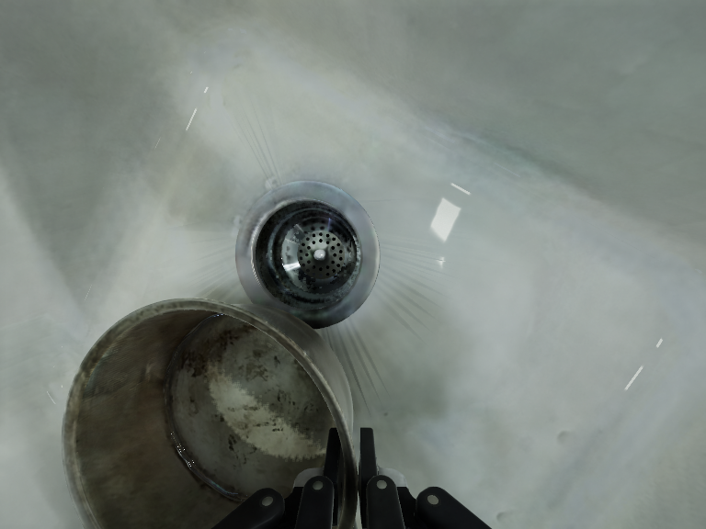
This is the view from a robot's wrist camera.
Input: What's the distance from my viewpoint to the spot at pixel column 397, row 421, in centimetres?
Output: 21.0 cm
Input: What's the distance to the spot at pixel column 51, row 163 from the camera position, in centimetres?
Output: 16.5 cm
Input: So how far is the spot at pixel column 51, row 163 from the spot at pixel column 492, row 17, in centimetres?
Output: 23.9 cm
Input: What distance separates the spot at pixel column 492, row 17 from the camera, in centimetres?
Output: 10.0 cm
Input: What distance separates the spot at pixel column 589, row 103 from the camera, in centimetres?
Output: 11.0 cm
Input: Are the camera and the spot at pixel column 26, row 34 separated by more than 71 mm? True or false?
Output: True
